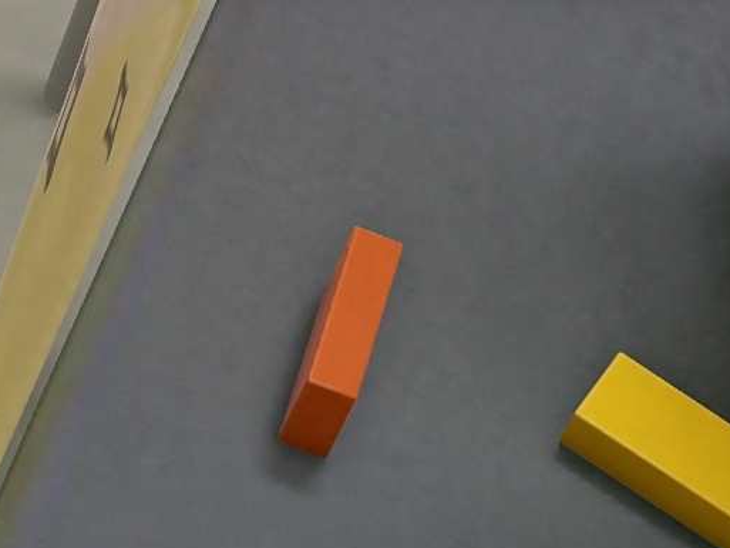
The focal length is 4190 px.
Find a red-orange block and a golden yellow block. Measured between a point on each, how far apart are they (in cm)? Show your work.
Red-orange block: pixel (337, 363), depth ≈ 110.0 cm
Golden yellow block: pixel (700, 491), depth ≈ 113.4 cm
Difference in the image plane ≈ 10.3 cm
Depth difference = 113.4 - 110.0 = 3.4 cm
Total distance = √(difference in the image plane² + depth difference²) = √(10.3² + 3.4²) = 10.8 cm
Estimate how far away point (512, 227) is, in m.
1.187
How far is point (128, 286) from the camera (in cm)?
112.9
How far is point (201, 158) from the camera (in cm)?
116.4
